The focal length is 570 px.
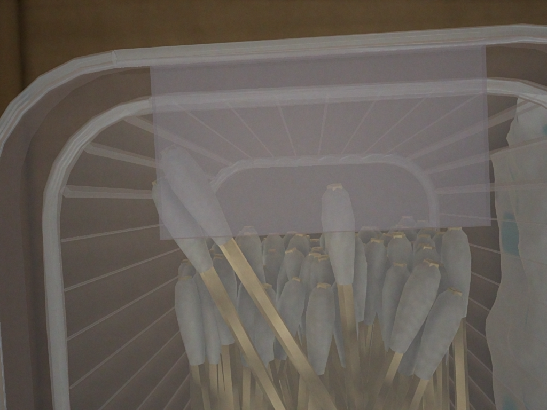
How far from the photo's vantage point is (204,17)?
0.516 ft

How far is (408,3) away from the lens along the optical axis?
156mm

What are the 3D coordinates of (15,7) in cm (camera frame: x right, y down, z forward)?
(-7.0, -5.4, 15.6)

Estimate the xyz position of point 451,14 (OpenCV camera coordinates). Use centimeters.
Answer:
(4.8, -5.2, 15.5)

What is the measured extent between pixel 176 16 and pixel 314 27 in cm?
3.8

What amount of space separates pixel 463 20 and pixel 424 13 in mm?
11

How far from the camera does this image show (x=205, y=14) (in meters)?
0.157

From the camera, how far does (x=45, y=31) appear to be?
0.159 m

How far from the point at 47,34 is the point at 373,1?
9.0cm

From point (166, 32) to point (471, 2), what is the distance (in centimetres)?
8.3

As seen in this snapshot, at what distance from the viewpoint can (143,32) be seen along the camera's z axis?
158 millimetres

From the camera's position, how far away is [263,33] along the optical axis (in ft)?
0.515

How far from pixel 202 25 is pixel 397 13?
5.3 cm

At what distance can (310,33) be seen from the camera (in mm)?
157

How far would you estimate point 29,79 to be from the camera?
6.28 inches

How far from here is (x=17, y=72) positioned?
157 mm

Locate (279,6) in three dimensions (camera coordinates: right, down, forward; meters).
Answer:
(0.002, -0.054, 0.157)

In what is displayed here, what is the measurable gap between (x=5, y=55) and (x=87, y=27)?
2.3 cm
